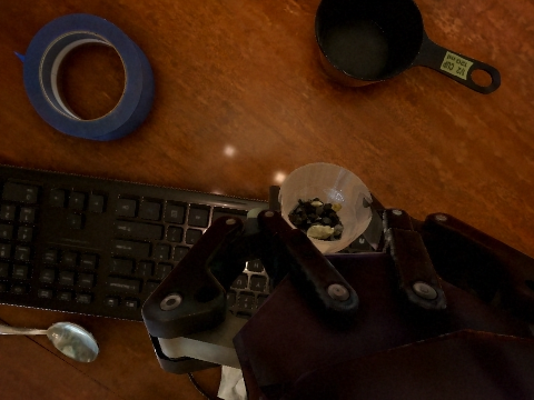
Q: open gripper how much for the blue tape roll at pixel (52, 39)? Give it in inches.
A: about 4.3 in
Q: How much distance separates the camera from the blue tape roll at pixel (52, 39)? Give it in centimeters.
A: about 22.7 cm
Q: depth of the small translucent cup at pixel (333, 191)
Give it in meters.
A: about 0.169 m
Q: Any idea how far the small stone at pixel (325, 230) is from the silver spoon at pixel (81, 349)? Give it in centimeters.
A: about 30.2 cm
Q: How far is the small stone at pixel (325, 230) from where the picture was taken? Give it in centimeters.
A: about 15.8 cm
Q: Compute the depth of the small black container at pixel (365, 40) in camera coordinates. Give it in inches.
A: about 9.8 in
